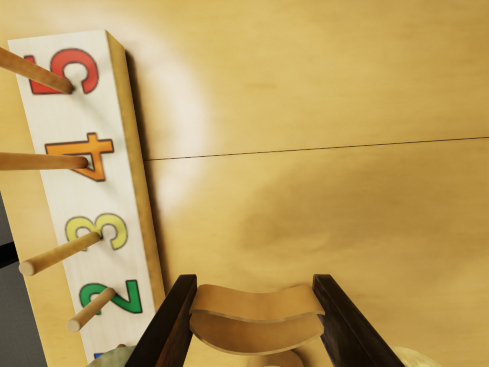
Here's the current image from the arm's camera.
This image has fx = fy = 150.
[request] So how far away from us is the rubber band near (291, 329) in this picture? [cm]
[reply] 6.5 centimeters
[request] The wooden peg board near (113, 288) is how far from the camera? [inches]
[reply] 3.9 inches
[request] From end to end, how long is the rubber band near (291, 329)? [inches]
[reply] 2.1 inches
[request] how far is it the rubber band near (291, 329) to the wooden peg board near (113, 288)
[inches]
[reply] 4.3 inches
